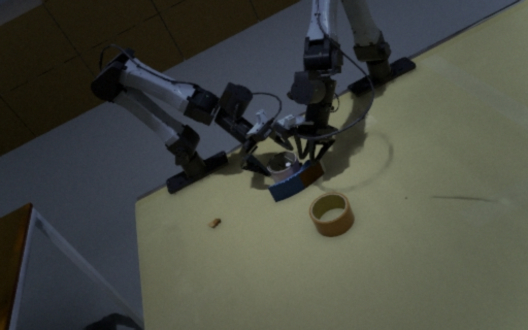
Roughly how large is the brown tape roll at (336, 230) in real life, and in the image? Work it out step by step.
Physical size ~ 10.0 cm
Edges: (323, 195), (341, 235)
Apparent size = sqrt((341 - 323)**2 + (235 - 195)**2) = 44 px
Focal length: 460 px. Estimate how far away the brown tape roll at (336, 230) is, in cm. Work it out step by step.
Depth = focal length * physical size / apparent size = 460 * 10.0 / 44 = 104.5 cm
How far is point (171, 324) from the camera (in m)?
1.010
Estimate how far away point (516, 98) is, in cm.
111.5
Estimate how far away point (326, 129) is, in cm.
106.9
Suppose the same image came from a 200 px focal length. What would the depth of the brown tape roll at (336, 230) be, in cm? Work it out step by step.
Depth = focal length * physical size / apparent size = 200 * 10.0 / 44 = 45.5 cm
